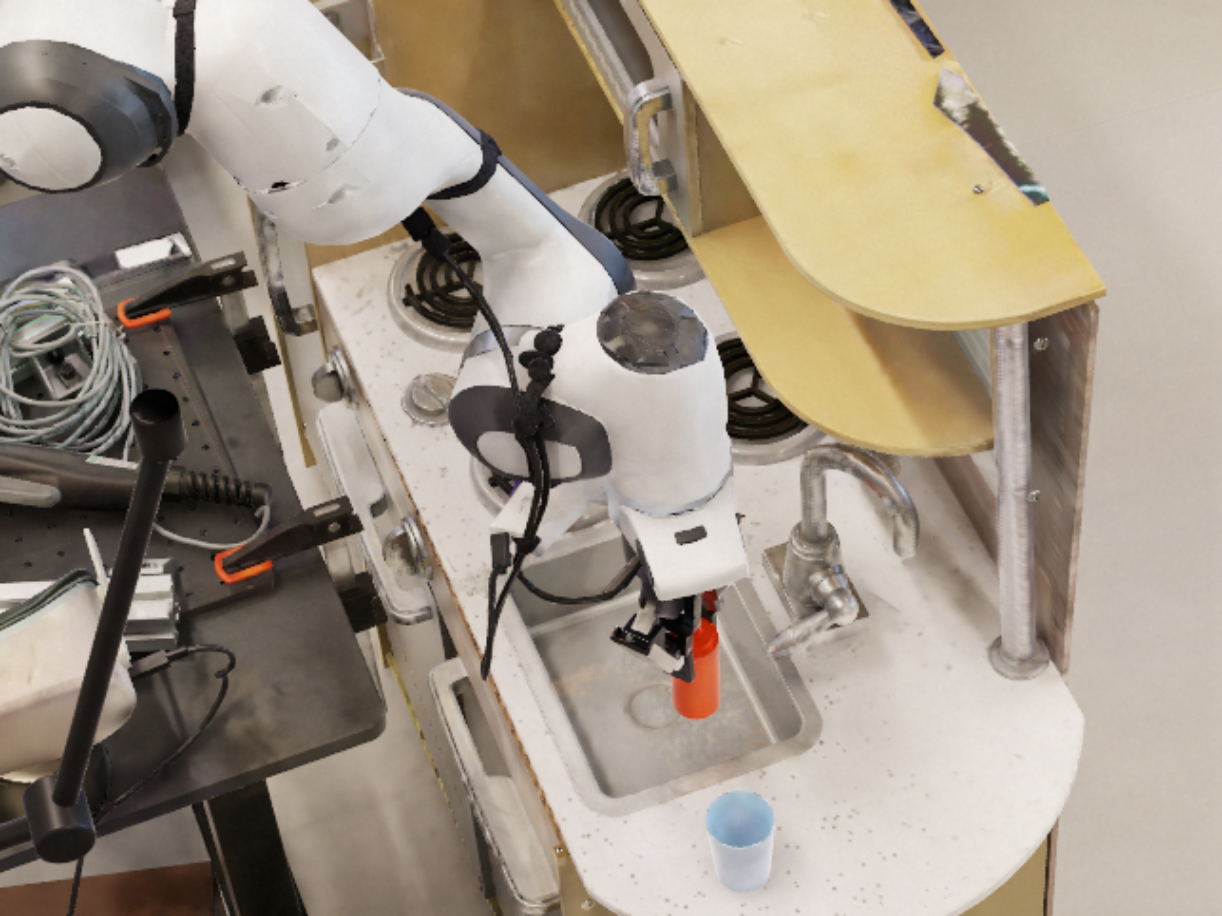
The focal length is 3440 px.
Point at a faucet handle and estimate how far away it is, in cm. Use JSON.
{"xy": [846, 607], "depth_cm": 251.4}
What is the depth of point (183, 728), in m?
2.39
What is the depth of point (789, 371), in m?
2.41
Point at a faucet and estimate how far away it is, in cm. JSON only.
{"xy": [905, 538], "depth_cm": 243.6}
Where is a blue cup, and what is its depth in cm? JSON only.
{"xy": [738, 844], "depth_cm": 244.2}
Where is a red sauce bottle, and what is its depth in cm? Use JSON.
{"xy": [706, 698], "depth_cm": 245.0}
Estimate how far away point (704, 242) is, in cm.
249.9
